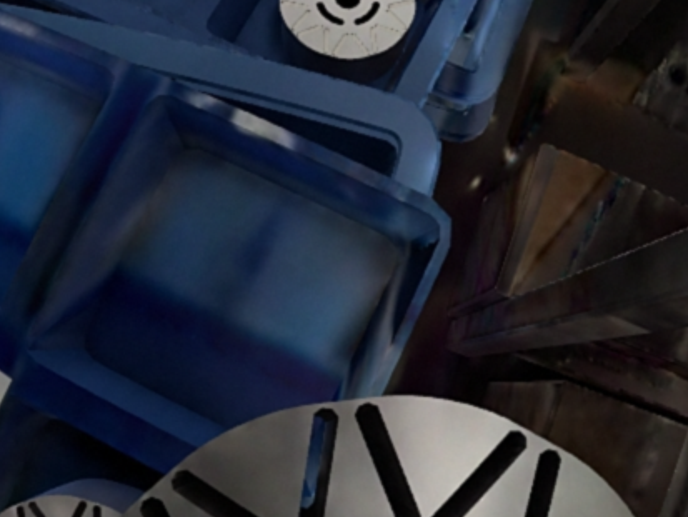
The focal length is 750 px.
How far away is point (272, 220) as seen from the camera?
10.73 inches

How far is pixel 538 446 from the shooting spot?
8.2cm

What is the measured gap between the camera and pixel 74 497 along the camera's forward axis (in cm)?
21.4

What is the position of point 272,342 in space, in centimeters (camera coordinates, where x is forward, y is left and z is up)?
(26.6, 2.6, -3.0)

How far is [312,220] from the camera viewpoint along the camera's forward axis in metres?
0.27

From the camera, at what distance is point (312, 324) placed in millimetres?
267

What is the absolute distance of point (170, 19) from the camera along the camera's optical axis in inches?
15.32

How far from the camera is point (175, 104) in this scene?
0.818 ft

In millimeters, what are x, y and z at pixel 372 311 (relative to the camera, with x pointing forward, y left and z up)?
(269, -10, -19)

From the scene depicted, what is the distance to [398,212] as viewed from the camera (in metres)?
0.25

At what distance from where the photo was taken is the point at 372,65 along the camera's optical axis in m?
0.40
